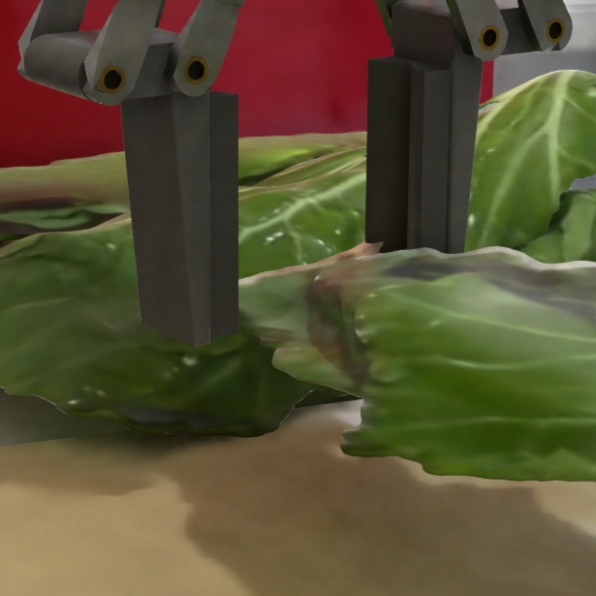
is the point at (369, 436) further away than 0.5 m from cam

No.

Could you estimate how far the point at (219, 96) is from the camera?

About 0.432 m.

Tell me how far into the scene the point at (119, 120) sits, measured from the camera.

About 0.720 m.

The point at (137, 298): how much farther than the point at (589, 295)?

About 0.114 m.

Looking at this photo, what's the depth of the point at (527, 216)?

About 0.615 m.

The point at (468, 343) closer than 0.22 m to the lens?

No.

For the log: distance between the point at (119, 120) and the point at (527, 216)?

About 0.173 m.

